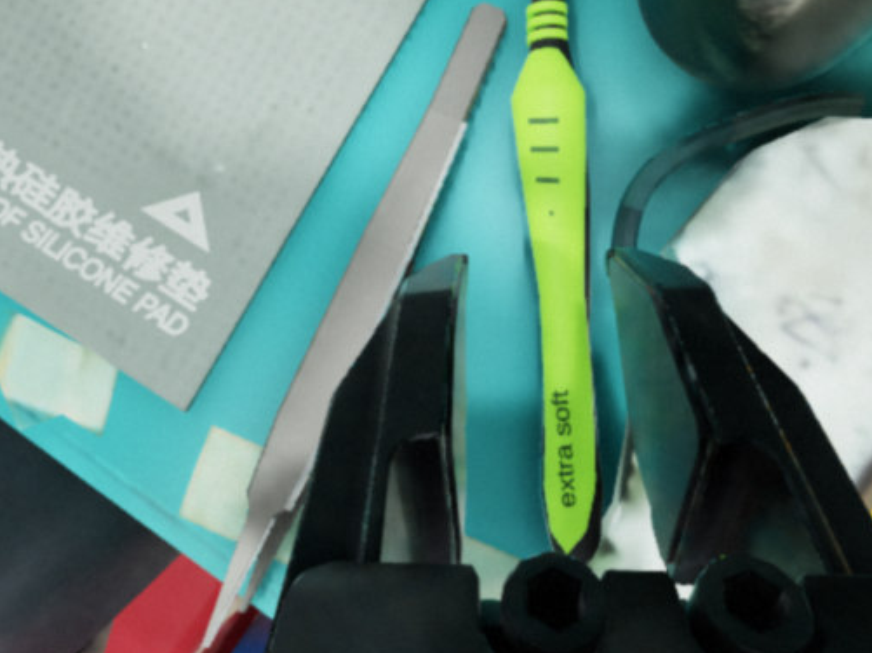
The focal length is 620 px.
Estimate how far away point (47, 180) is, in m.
0.163
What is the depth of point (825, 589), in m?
0.031
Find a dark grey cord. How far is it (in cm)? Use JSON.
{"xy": [622, 235], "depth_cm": 14.7}
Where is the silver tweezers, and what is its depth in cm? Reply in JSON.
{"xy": [272, 509], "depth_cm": 13.5}
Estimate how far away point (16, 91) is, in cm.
16.3
